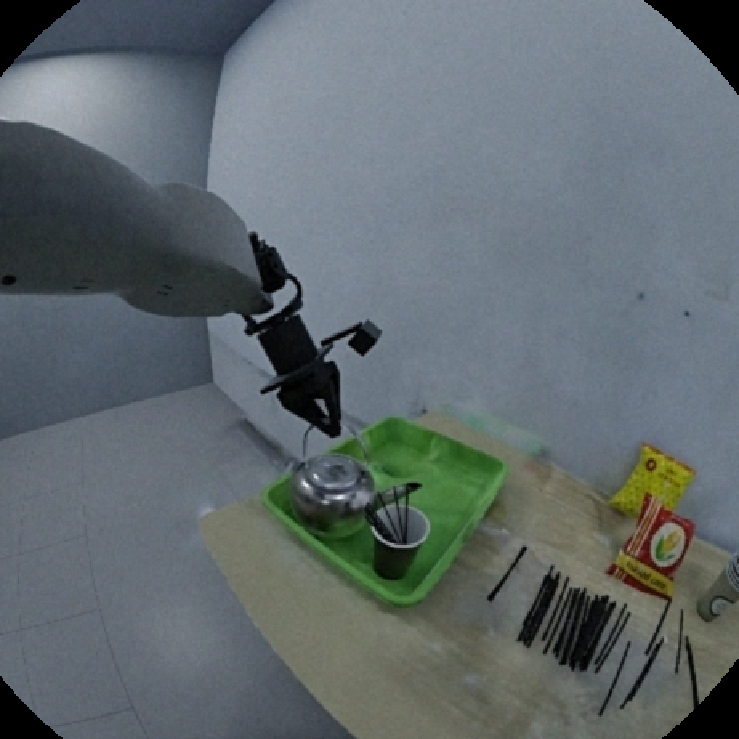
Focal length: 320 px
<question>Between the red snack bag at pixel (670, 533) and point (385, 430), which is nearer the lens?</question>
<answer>red snack bag at pixel (670, 533)</answer>
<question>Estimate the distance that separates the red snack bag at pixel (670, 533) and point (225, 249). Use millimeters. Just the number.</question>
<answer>669</answer>
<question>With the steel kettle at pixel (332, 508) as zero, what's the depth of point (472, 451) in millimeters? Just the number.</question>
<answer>186</answer>
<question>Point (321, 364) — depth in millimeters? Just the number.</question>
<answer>369</answer>
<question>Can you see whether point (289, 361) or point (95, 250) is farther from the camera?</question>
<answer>point (289, 361)</answer>
